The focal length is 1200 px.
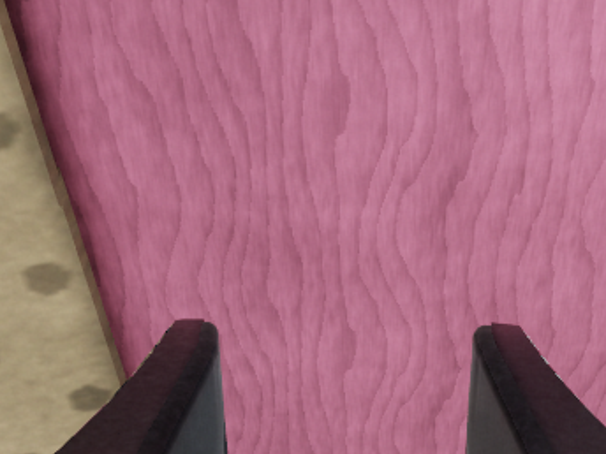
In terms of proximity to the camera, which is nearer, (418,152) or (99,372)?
(418,152)

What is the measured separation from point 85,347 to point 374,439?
0.07 m

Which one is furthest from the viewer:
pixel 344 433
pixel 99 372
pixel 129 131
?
pixel 344 433

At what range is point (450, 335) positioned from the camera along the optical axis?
0.25 m

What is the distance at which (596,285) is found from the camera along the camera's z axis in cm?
23.7

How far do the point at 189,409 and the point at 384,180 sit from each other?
99mm

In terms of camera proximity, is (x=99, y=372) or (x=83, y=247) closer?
(x=83, y=247)

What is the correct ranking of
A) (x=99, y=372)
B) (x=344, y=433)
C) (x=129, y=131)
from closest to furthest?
(x=129, y=131) → (x=99, y=372) → (x=344, y=433)

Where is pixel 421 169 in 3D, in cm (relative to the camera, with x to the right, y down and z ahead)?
(2.1, -1.0, 21.4)

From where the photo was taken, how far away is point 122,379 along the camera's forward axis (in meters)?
0.25

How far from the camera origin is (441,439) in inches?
10.68

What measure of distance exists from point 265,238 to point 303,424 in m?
0.06

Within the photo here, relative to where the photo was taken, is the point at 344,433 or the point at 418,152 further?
the point at 344,433

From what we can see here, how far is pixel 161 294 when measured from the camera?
235 mm

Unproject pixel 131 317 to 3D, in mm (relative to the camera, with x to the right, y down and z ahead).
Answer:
(-34, 18, 239)

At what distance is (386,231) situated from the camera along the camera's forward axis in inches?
8.85

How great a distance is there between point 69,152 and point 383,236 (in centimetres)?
5.9

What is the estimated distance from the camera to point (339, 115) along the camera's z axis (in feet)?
0.67

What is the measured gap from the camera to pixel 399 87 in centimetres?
20.1

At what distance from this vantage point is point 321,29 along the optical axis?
0.19 meters

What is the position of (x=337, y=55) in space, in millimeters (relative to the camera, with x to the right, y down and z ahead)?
(6, -28, 197)

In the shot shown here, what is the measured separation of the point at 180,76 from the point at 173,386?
84mm

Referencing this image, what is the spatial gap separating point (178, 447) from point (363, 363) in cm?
13.4
